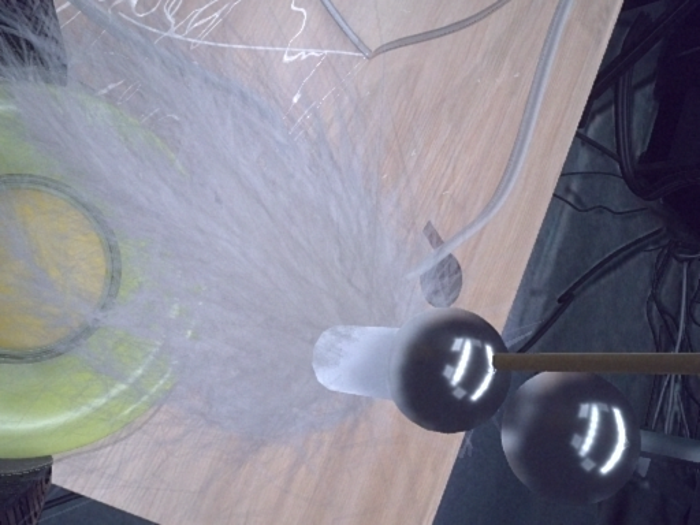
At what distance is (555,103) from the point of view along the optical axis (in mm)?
705

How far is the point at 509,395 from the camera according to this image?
168.7cm

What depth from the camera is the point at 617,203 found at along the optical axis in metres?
1.952

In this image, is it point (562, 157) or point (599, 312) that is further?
point (599, 312)

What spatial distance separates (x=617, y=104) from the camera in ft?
6.321

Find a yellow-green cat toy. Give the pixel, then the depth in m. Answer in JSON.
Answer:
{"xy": [276, 252], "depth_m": 0.050}

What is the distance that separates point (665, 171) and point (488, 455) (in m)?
0.853

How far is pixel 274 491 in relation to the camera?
51.3 cm

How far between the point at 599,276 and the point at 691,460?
483 millimetres

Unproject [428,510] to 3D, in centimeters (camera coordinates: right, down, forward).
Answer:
(6.3, 19.9, 60.1)

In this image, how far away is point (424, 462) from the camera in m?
0.598

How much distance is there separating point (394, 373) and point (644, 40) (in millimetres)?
1882

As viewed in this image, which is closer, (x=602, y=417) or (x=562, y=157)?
(x=602, y=417)

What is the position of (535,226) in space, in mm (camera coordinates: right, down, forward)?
(170, -33, 685)

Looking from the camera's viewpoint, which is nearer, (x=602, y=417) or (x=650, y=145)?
(x=602, y=417)

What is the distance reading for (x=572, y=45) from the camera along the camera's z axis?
721 millimetres

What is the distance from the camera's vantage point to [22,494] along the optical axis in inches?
6.09
